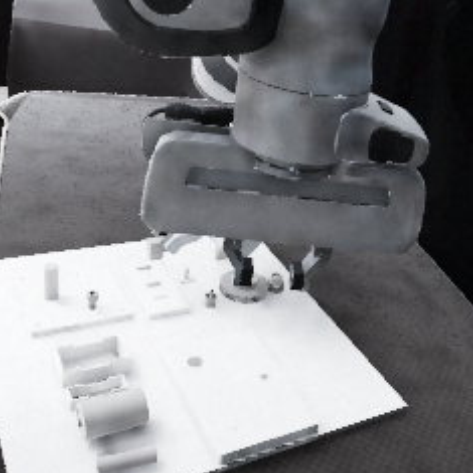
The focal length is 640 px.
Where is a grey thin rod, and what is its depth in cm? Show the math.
Location: (121, 461)
Opposite edges: (97, 467), (156, 453)
Size in the image = √((156 − 97)² + (467 − 453)²) = 61 px
Real size ≈ 5.0 cm
Distance from the camera = focal length × real size ÷ size in the image = 640 × 5.0 ÷ 61 = 52.5 cm
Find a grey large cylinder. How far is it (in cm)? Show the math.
Location: (115, 405)
Opposite edges: (76, 423), (146, 404)
Size in the image = √((146 − 76)² + (423 − 404)²) = 73 px
Real size ≈ 6.2 cm
Distance from the camera = focal length × real size ÷ size in the image = 640 × 6.2 ÷ 73 = 54.4 cm
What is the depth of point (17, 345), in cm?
66.0
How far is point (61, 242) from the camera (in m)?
0.850
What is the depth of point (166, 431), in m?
0.592
